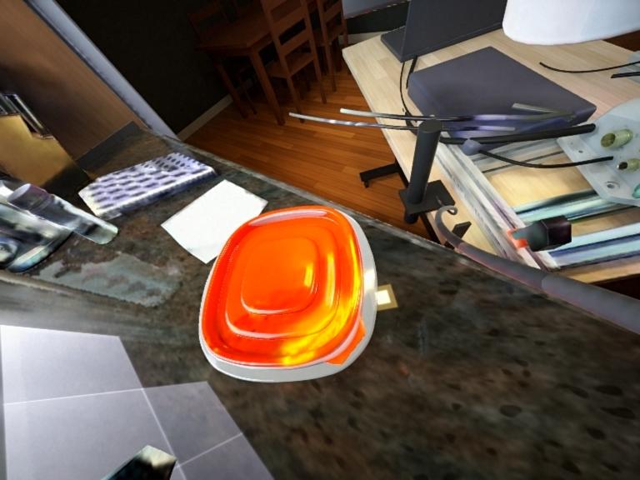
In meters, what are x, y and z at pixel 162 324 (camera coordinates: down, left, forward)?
(0.128, 0.237, 0.306)

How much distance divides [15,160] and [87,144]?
0.209 meters

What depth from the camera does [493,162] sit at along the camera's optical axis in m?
0.390

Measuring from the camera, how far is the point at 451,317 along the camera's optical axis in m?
0.220

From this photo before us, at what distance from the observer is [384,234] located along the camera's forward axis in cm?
29.1

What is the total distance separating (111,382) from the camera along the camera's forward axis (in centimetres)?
27.9

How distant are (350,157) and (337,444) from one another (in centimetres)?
184.0

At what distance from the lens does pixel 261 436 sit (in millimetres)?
209

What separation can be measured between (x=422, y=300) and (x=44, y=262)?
0.792m

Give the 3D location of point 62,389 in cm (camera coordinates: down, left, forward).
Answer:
(21.6, 37.0, 29.2)

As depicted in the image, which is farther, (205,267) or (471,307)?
(205,267)

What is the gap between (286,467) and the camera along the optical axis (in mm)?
192

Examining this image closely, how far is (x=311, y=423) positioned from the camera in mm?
204

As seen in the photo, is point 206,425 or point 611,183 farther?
point 611,183

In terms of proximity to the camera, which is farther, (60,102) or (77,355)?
(60,102)

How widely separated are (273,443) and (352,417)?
0.084 m

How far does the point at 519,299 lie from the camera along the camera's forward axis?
21.3cm
